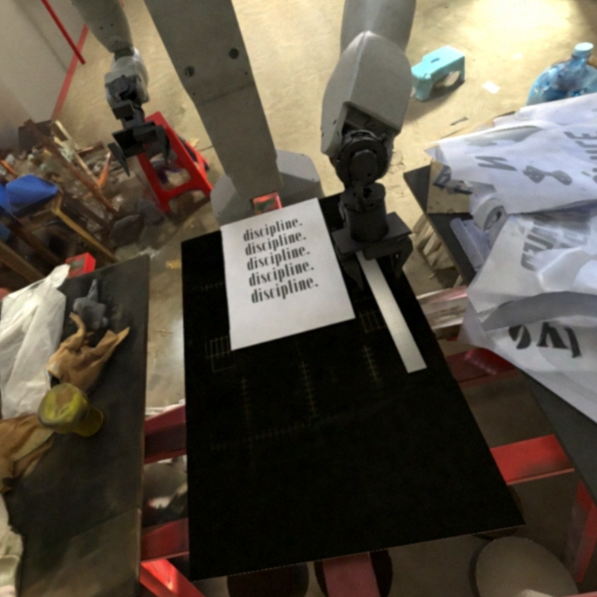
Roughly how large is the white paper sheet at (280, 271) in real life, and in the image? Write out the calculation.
Real span ≈ 21.1 cm
Edge pixels: (225, 286), (336, 257)
Span in the image = √((336 − 225)² + (286 − 257)²) = 115 px
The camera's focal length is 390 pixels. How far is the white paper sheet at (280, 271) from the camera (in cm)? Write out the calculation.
Distance from the camera = focal length × real span ÷ span in the image = 390 × 21.1 ÷ 115 = 71.6 cm
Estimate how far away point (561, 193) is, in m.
0.573
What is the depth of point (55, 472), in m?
0.622
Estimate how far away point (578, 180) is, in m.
0.585
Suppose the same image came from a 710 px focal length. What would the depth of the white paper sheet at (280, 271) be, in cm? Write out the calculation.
Distance from the camera = focal length × real span ÷ span in the image = 710 × 21.1 ÷ 115 = 130.3 cm
